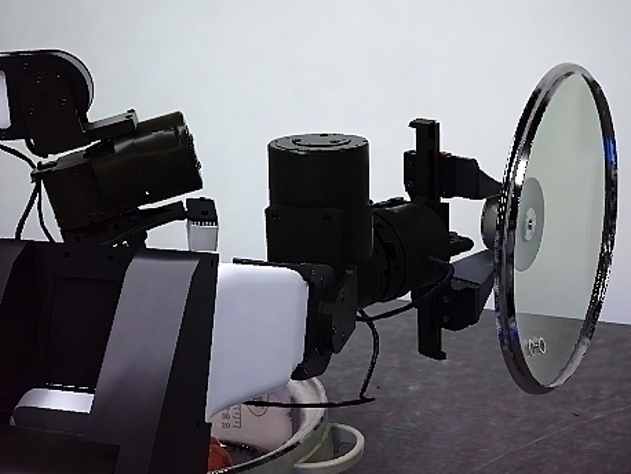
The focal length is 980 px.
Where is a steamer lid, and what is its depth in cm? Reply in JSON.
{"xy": [551, 221], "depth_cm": 74.7}
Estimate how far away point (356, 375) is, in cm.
114.8
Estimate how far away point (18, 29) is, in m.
1.550
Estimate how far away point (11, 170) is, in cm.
160.9
